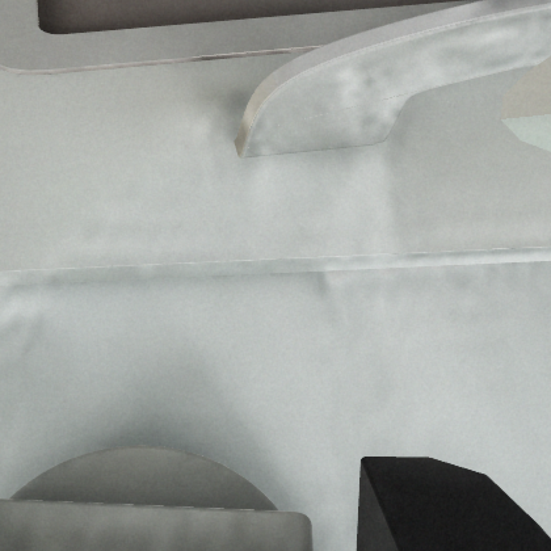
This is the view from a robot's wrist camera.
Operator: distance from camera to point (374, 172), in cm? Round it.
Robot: I'd say 19cm.
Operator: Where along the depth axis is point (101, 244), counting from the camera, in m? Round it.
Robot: Roughly 0.17m from the viewpoint.
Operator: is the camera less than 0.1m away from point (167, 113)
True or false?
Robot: false
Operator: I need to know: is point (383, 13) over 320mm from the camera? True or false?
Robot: false
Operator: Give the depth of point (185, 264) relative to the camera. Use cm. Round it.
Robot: Point (185, 264) sits about 17cm away.
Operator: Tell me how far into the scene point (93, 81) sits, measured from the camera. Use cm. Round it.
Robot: It's about 20cm away.
